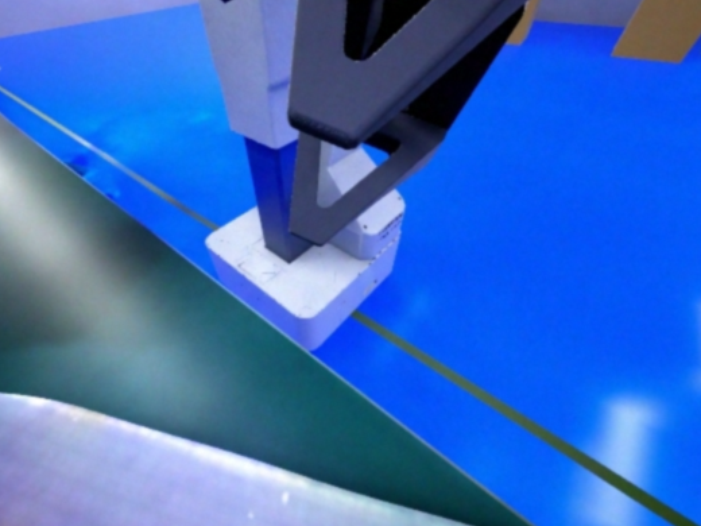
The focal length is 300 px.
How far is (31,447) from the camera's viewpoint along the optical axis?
0.106 metres

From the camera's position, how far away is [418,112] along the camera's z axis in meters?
0.139

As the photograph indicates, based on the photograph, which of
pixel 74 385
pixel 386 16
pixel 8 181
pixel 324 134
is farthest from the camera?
pixel 8 181

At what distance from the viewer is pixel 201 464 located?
113mm

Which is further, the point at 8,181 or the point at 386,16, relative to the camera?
the point at 8,181

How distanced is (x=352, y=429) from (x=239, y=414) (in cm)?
6.2

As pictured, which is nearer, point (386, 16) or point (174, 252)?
point (386, 16)

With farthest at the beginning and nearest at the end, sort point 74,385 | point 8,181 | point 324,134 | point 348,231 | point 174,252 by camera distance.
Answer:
point 348,231 > point 8,181 > point 174,252 > point 74,385 > point 324,134

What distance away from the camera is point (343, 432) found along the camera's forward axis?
15.8 cm

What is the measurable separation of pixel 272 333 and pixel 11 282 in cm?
21.7

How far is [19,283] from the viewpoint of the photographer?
0.653 feet

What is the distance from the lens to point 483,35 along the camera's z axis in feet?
0.225

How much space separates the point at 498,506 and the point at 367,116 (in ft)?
0.568

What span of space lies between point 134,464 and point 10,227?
29.4 cm

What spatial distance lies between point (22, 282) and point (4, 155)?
27.3cm

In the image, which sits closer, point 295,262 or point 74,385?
point 74,385

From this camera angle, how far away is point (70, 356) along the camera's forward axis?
0.546 ft

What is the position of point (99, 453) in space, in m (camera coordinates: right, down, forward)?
(-0.105, 0.079, 0.109)

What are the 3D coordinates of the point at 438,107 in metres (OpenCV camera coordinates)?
(0.034, -0.064, 0.133)

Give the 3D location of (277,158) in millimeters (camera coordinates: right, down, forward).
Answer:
(-179, -239, 677)

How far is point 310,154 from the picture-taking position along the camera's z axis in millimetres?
125

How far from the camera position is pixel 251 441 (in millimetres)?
149

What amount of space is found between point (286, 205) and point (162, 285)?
1.939 ft
